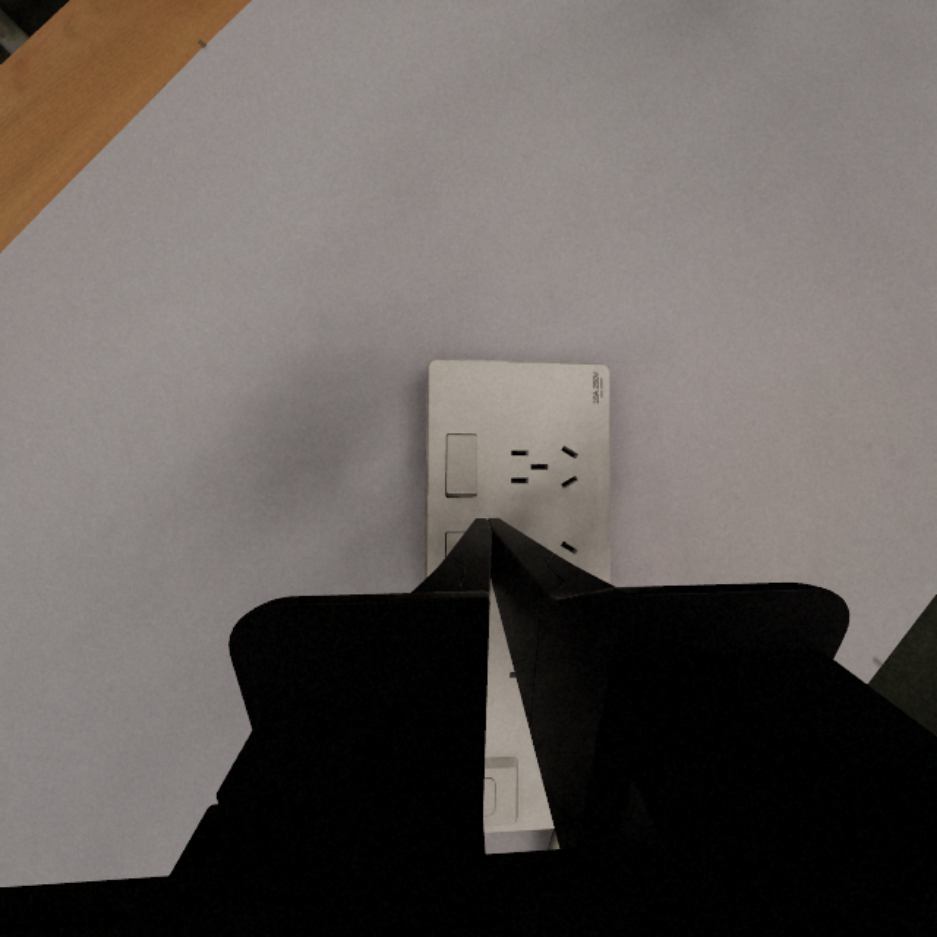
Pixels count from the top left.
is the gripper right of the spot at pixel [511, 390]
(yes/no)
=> No.
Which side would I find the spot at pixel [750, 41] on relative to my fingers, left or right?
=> For the spot at pixel [750, 41], it's right.
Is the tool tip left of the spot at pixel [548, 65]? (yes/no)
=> Yes.
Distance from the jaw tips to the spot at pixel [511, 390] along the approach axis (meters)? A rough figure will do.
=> Roughly 0.05 m ahead of the tips.
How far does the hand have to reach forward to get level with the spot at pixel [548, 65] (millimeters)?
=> Approximately 129 mm.
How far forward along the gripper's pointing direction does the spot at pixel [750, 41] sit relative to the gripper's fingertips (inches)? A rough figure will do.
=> The spot at pixel [750, 41] is 5 in ahead.
